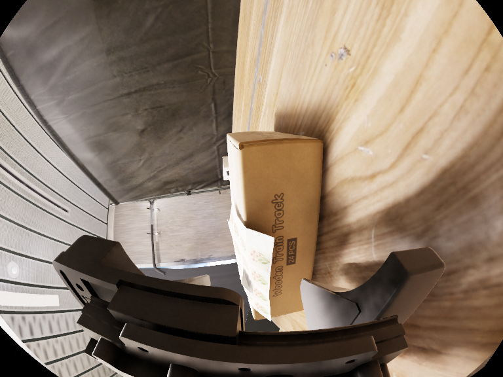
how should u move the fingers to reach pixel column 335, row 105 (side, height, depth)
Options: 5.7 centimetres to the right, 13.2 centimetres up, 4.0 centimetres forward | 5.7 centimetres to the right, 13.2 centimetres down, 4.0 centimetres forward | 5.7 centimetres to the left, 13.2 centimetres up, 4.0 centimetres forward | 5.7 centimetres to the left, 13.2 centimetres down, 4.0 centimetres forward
5.7 centimetres to the right, 13.2 centimetres up, 4.0 centimetres forward
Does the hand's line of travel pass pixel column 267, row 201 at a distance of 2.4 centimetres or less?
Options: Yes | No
No
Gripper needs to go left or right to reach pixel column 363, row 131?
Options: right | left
right
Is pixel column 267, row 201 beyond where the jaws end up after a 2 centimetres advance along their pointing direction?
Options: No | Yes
Yes
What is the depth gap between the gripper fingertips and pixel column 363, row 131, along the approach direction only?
0.9 centimetres.
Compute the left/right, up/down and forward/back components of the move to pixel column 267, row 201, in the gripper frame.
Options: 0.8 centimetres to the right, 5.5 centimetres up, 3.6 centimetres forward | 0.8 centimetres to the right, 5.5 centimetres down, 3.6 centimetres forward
0.8 centimetres to the right, 5.5 centimetres up, 3.6 centimetres forward
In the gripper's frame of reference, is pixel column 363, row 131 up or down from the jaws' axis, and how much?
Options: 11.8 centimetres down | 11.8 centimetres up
11.8 centimetres up
